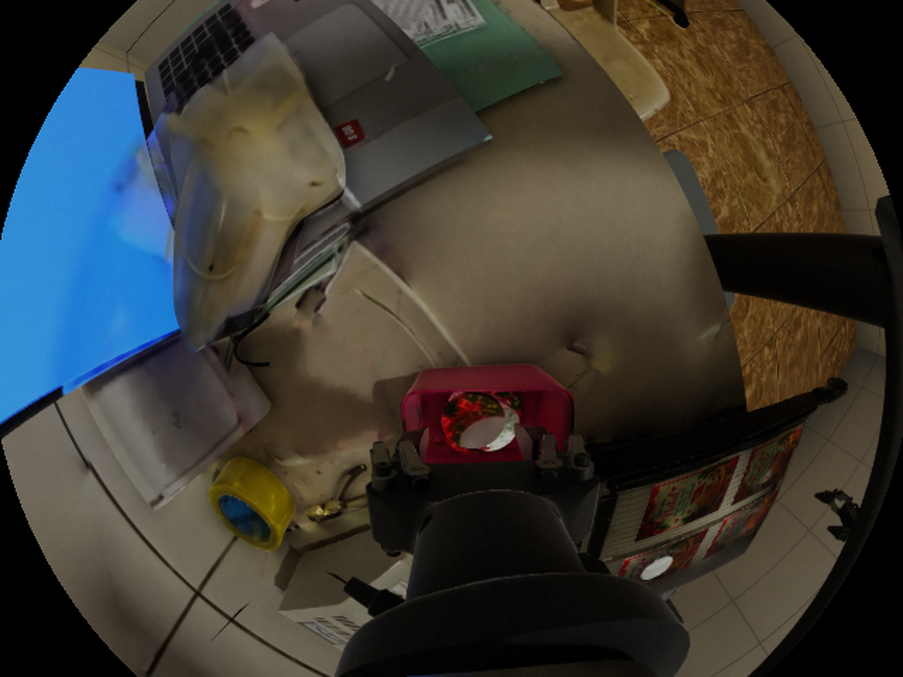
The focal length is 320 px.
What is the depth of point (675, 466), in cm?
24.5
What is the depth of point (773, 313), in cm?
103.3
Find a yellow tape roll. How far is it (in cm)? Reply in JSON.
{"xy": [254, 492], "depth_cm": 26.9}
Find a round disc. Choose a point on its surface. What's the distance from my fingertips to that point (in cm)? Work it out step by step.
Where the fingertips would meet: at (471, 428), depth ≈ 22.7 cm
Round disc: at (467, 415), depth ≈ 25.5 cm
Forward = object depth - fingertip depth = 25.5 - 22.7 = 2.8 cm
Right of the fingertips ≈ -0.2 cm
Down from the fingertips ≈ -0.4 cm
Total distance = sqrt(forward^2 + right^2 + down^2) = sqrt(2.8^2 + (-0.2)^2 + (-0.4)^2) = 2.8 cm
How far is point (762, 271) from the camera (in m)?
0.36
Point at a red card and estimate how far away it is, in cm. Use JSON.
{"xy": [670, 494], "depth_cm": 27.0}
